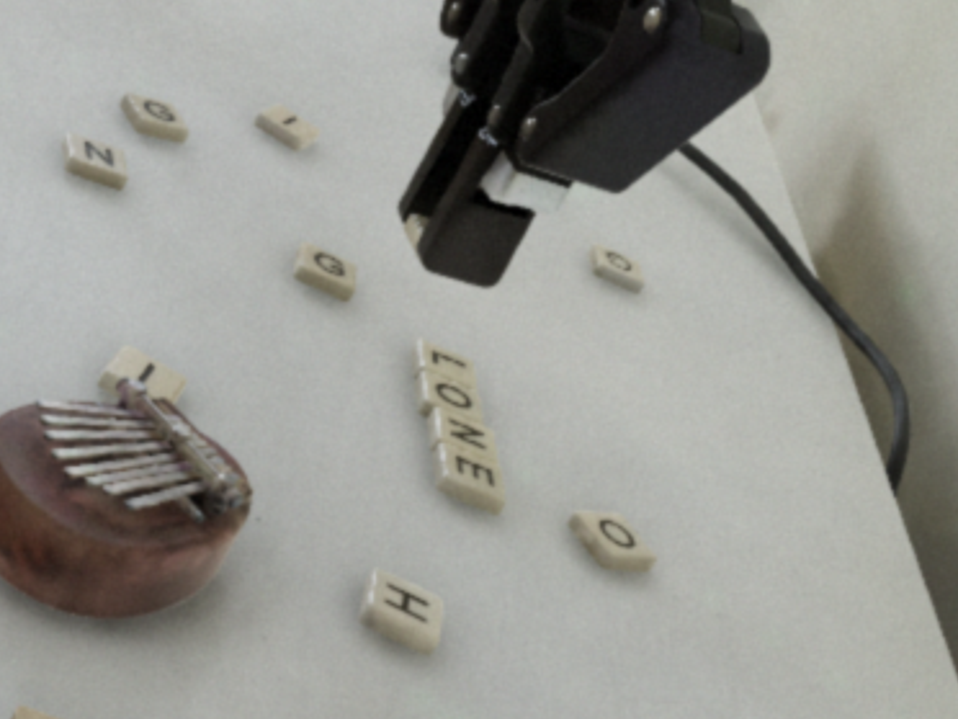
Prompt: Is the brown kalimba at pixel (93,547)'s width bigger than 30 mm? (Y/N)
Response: Y

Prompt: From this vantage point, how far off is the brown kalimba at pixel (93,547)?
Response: 435 mm

